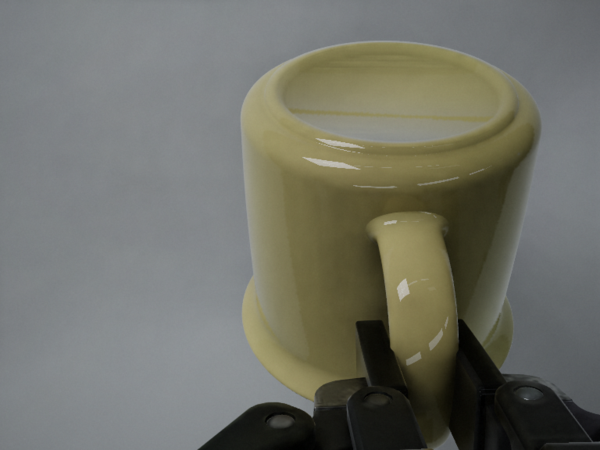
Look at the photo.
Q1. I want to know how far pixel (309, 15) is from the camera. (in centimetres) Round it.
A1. Roughly 28 centimetres from the viewpoint.

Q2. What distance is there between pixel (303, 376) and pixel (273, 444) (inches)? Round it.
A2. About 4 inches.

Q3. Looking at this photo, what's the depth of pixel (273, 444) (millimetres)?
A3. Around 109 millimetres.

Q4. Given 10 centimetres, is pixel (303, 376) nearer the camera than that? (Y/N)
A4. N

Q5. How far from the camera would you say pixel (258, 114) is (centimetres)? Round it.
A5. Somewhere near 18 centimetres.

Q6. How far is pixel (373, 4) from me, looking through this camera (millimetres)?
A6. 284 millimetres.

